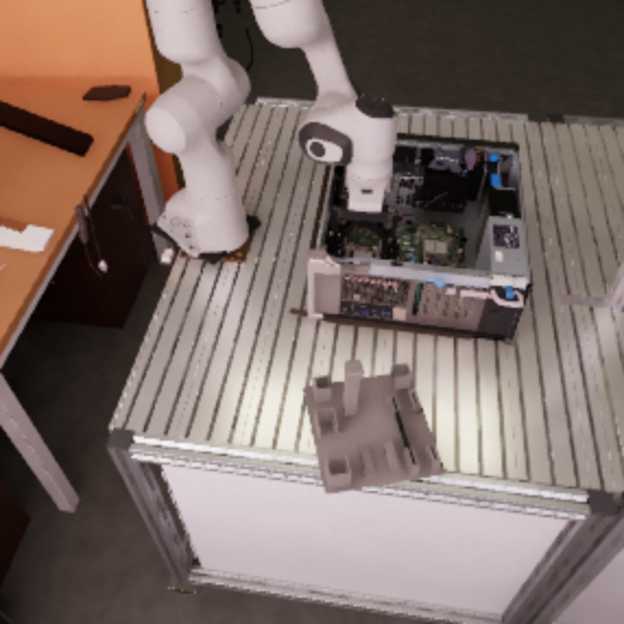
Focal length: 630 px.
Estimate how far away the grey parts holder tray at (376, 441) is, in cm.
108.1
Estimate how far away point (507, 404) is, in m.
1.171
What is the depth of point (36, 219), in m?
1.688
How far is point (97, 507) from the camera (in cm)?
191.9
